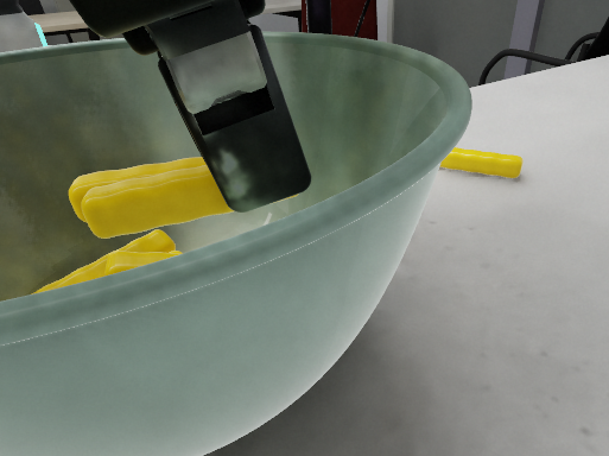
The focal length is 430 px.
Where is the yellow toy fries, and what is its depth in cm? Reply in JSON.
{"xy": [188, 196], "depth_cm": 10.4}
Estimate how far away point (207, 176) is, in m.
0.10
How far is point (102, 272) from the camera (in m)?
0.15
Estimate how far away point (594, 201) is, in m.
0.23
